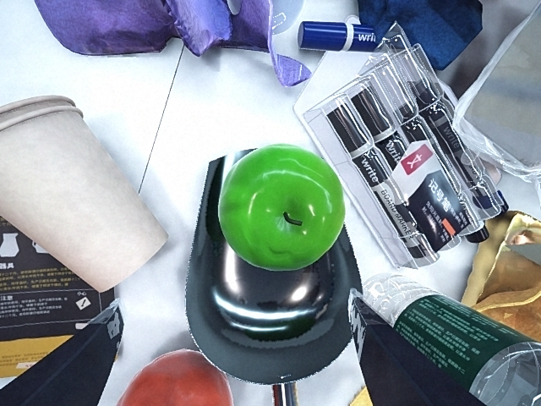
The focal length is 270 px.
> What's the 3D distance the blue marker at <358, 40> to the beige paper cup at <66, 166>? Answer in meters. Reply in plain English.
The actual distance between the blue marker at <358, 40> and the beige paper cup at <66, 166> is close to 0.213 m.
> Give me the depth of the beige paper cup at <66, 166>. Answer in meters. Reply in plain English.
Looking through the camera, the beige paper cup at <66, 166> is about 0.137 m away.
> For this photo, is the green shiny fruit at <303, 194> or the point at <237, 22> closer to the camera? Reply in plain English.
Weighing the green shiny fruit at <303, 194> against the point at <237, 22> for camera distance, the nearer is the green shiny fruit at <303, 194>.
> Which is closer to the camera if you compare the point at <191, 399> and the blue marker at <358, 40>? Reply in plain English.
Of the point at <191, 399> and the blue marker at <358, 40>, the camera is closer to the point at <191, 399>.
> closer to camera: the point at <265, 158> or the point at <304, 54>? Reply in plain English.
From the camera's viewpoint, the closer of the point at <265, 158> and the point at <304, 54> is the point at <265, 158>.
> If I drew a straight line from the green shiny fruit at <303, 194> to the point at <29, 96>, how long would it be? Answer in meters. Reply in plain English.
The distance from the green shiny fruit at <303, 194> to the point at <29, 96> is 0.205 m.
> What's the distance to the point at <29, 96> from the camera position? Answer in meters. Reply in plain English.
The camera is separated from the point at <29, 96> by 0.188 m.
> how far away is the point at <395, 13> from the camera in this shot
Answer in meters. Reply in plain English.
The distance from the camera to the point at <395, 13> is 0.195 m.
